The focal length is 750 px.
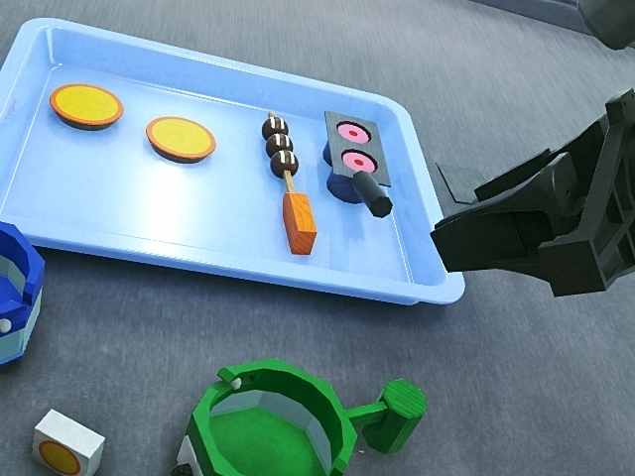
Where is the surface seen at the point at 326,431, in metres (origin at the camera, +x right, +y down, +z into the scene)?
(0.005, 0.100, 0.383)

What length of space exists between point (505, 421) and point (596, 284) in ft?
0.80

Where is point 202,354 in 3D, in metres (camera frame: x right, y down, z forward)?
(-0.068, 0.069, 0.445)

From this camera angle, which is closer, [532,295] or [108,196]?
[108,196]

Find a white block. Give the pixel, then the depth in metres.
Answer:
(77, 446), 0.348 metres

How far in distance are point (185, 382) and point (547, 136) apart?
1.785ft

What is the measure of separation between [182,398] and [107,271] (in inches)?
4.09

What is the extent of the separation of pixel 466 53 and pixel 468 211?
25.10 inches

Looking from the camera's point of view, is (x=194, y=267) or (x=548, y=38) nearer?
(x=194, y=267)

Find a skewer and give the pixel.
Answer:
(295, 210)

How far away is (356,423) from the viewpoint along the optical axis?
38.9cm

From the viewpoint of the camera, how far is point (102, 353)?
1.389 feet

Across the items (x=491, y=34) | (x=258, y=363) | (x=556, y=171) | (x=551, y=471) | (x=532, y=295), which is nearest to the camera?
(x=556, y=171)

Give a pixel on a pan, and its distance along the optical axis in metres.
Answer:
[341, 180], 0.593 metres

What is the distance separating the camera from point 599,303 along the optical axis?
0.61m

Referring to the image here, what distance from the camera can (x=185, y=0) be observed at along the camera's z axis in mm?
792

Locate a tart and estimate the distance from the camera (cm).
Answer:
(185, 139), 58.0 cm

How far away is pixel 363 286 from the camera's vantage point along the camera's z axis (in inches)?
19.16

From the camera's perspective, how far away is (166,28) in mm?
733

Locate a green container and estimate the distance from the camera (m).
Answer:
[313,433], 0.401 m

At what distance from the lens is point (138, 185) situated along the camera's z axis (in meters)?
0.54

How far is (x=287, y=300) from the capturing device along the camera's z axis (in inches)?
19.72
